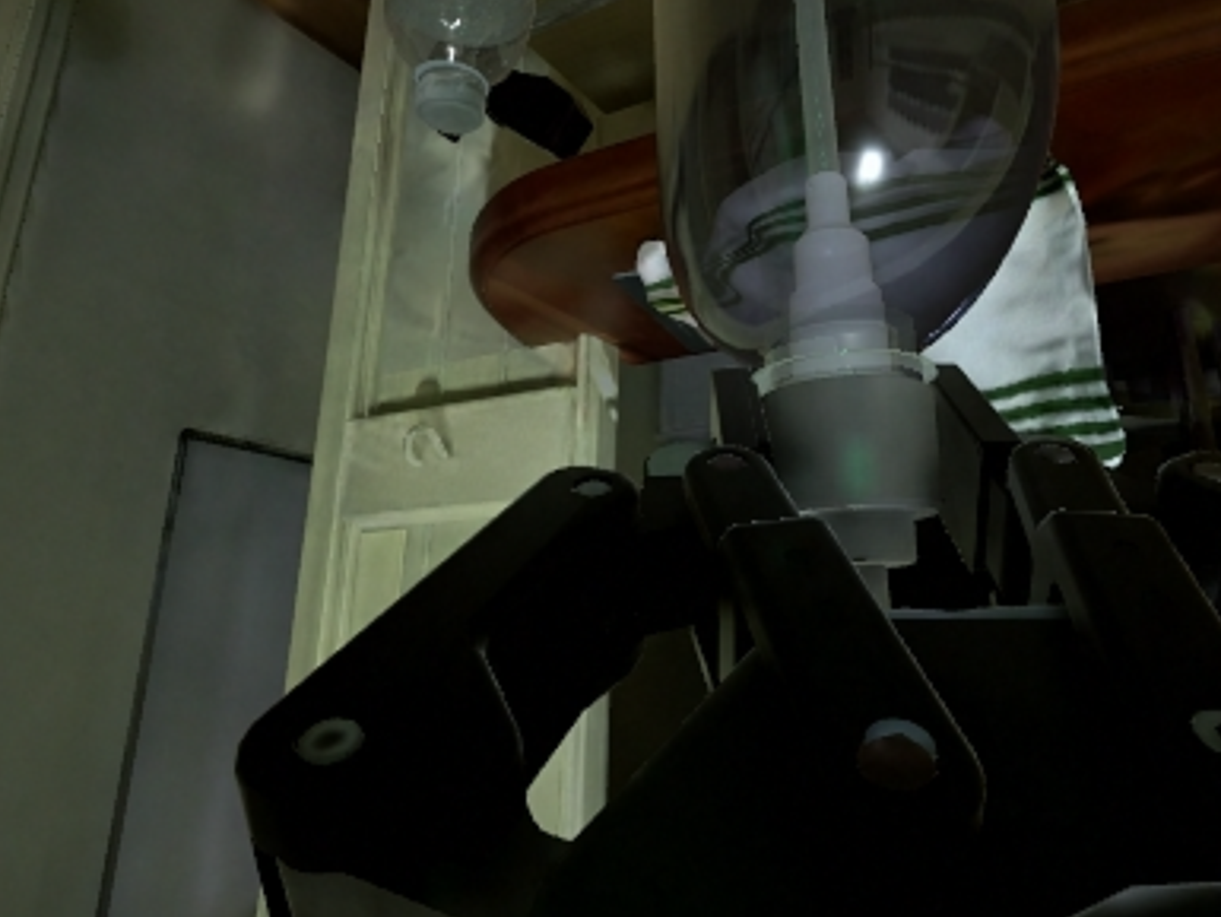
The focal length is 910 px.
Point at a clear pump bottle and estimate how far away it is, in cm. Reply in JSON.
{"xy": [838, 90], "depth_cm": 12.4}
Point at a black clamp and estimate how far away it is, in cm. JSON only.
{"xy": [562, 125], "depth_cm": 54.6}
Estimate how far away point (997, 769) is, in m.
0.07
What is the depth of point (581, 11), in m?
0.59
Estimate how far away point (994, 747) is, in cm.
7.8
